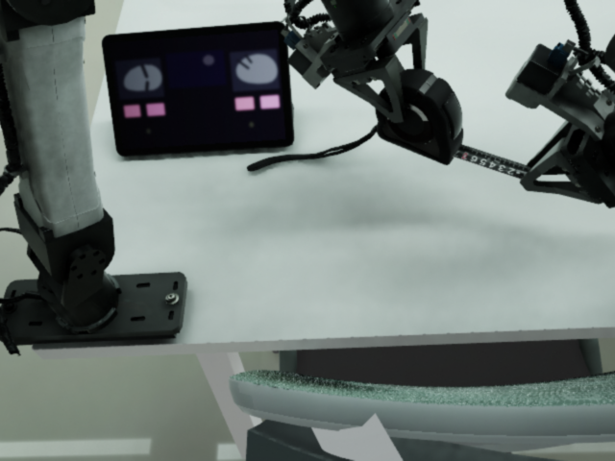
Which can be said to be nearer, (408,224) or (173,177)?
(408,224)

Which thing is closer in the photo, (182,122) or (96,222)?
(96,222)

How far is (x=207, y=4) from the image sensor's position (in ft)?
3.271

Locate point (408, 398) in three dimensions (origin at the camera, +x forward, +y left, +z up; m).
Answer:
(0.444, -0.070, -0.115)

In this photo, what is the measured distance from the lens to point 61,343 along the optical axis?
0.680 metres

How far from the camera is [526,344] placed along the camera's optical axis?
89.6 centimetres

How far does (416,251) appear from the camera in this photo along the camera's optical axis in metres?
0.704

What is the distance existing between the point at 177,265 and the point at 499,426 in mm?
442

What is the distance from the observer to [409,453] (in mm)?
496

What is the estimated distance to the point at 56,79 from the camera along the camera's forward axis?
1.527 feet

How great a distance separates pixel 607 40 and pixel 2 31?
29.68 inches

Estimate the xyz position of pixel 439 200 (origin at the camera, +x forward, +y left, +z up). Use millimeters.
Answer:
(740, -151, 35)

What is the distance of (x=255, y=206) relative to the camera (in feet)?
2.494

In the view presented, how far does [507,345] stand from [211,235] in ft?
1.458

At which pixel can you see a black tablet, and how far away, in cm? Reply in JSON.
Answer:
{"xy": [226, 106], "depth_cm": 79.4}

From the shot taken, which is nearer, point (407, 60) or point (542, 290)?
point (542, 290)

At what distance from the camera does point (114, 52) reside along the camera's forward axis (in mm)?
788

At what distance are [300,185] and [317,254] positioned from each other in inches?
4.00

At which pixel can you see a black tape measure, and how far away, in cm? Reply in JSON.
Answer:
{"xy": [424, 110], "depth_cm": 64.8}
